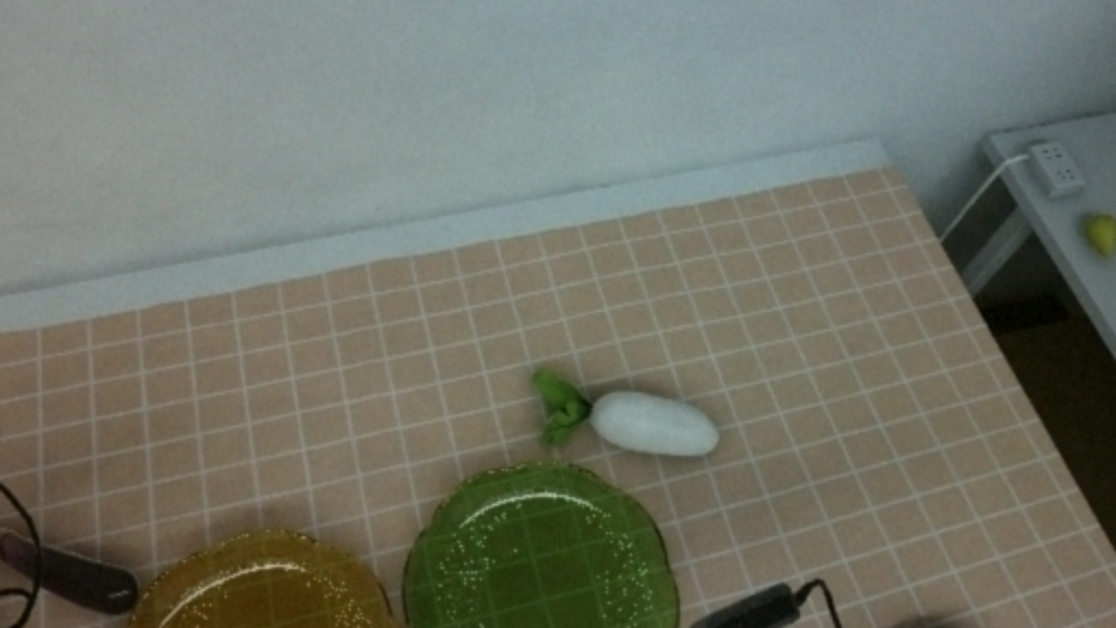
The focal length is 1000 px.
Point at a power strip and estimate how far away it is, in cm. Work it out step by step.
Pixel: (1053, 179)
Opposite edges: (1037, 144), (1070, 193)
Size in pixels = √((1070 - 1037)² + (193 - 144)²) = 59 px
Physical size ≈ 7.6 cm
Depth = focal length · physical size / size in pixels = 1000 · 7.6 / 59 = 128.8 cm
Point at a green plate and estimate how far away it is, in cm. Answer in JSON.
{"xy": [493, 626], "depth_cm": 91.0}
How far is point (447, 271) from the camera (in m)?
1.113
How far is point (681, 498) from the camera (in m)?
0.996
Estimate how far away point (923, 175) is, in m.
1.408
